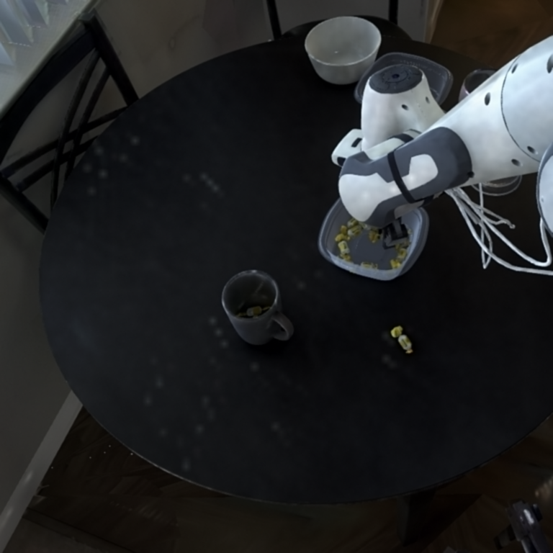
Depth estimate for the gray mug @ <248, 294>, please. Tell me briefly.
Looks like 1.00 metres.
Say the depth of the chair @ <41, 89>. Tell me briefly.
1.32 metres or so.
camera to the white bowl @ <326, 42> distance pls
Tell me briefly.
Roughly 1.35 metres.
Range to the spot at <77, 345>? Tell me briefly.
Looks like 1.05 metres.
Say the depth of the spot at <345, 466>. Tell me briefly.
0.88 metres from the camera.
